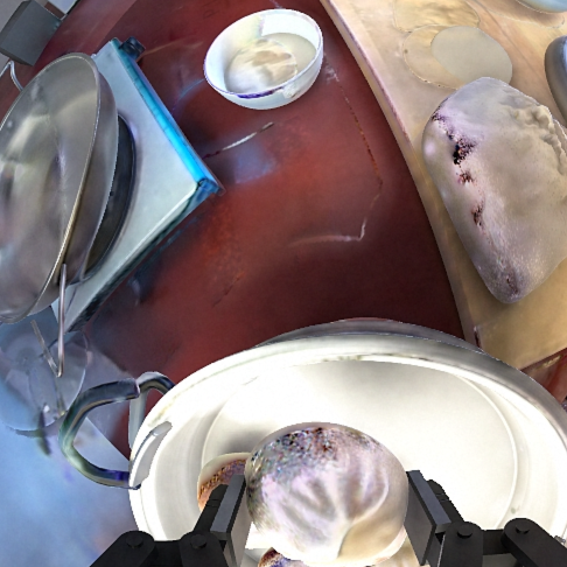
<question>how far sideways is the dough wrapper located at x=464, y=47 from the tool tip
Measure in centimeters. Answer in JSON. Count right as positive.</question>
<answer>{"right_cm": 16.3}</answer>
<question>Camera frame question: should the TCP go up or down to point at the dough wrapper located at x=464, y=47? Answer in JSON.</question>
<answer>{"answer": "up"}</answer>
<question>5 centimeters forward along the gripper axis — would that still leave it short of the dough wrapper located at x=464, y=47? Answer in JSON.</question>
<answer>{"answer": true}</answer>
